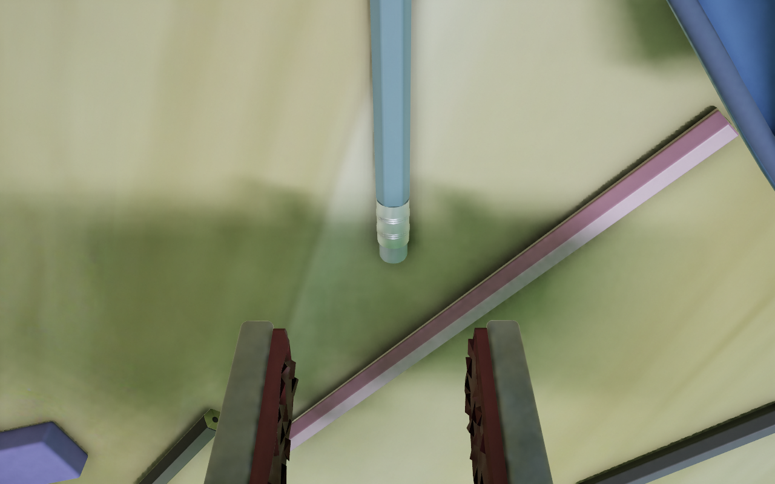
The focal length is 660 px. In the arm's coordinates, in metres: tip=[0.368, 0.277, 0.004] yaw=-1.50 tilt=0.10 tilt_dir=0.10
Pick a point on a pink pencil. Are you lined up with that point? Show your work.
Pink pencil: pixel (402, 359)
Spot straight below the gripper: (382, 203)
Error right in the image ≈ 0.005 m
Error up in the image ≈ -0.054 m
Image right, in the arm's axes = (cos(yaw), sin(yaw)) = (cos(-1.50), sin(-1.50)) = (0.071, -0.997)
Image up, in the arm's axes = (-sin(yaw), cos(yaw)) = (0.997, 0.071)
Move = error right × image right + error up × image up = 0.005 × (0.071, -0.997) + (-0.054) × (0.997, 0.071) = (-0.053, -0.009) m
Goal = tip + move = (0.368, 0.277) + (-0.053, -0.009) = (0.315, 0.268) m
Length of the move = √((-0.053)² + (-0.009)²) = 0.054 m
Lined up (within 0.02 m)? 0.054 ≥ 0.02, so no
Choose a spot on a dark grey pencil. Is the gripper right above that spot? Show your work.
Dark grey pencil: pixel (706, 441)
Spot straight below the gripper: (382, 203)
Error right in the image ≈ 0.104 m
Error up in the image ≈ -0.097 m
Image right, in the arm's axes = (cos(yaw), sin(yaw)) = (cos(-1.50), sin(-1.50)) = (0.071, -0.997)
Image up, in the arm's axes = (-sin(yaw), cos(yaw)) = (0.997, 0.071)
Move = error right × image right + error up × image up = 0.104 × (0.071, -0.997) + (-0.097) × (0.997, 0.071) = (-0.089, -0.111) m
Goal = tip + move = (0.368, 0.277) + (-0.089, -0.111) = (0.279, 0.166) m
Length of the move = √((-0.089)² + (-0.111)²) = 0.142 m
Lined up (within 0.02 m)? 0.142 ≥ 0.02, so no
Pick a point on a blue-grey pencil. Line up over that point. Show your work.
Blue-grey pencil: pixel (388, 52)
Spot straight below the gripper: (382, 203)
Error right in the image ≈ 0.002 m
Error up in the image ≈ 0.037 m
Image right, in the arm's axes = (cos(yaw), sin(yaw)) = (cos(-1.50), sin(-1.50)) = (0.071, -0.997)
Image up, in the arm's axes = (-sin(yaw), cos(yaw)) = (0.997, 0.071)
Move = error right × image right + error up × image up = 0.002 × (0.071, -0.997) + 0.037 × (0.997, 0.071) = (0.037, 0.001) m
Goal = tip + move = (0.368, 0.277) + (0.037, 0.001) = (0.405, 0.278) m
Length of the move = √(0.037² + 0.001²) = 0.037 m
Lined up already (within 0.02 m)? 0.037 ≥ 0.02, so no
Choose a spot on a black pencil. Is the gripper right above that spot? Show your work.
Black pencil: pixel (165, 474)
Spot straight below the gripper: (382, 203)
Error right in the image ≈ -0.074 m
Error up in the image ≈ -0.112 m
Image right, in the arm's axes = (cos(yaw), sin(yaw)) = (cos(-1.50), sin(-1.50)) = (0.071, -0.997)
Image up, in the arm's axes = (-sin(yaw), cos(yaw)) = (0.997, 0.071)
Move = error right × image right + error up × image up = -0.074 × (0.071, -0.997) + (-0.112) × (0.997, 0.071) = (-0.117, 0.066) m
Goal = tip + move = (0.368, 0.277) + (-0.117, 0.066) = (0.251, 0.343) m
Length of the move = √((-0.117)² + 0.066²) = 0.134 m
Lined up (within 0.02 m)? 0.134 ≥ 0.02, so no
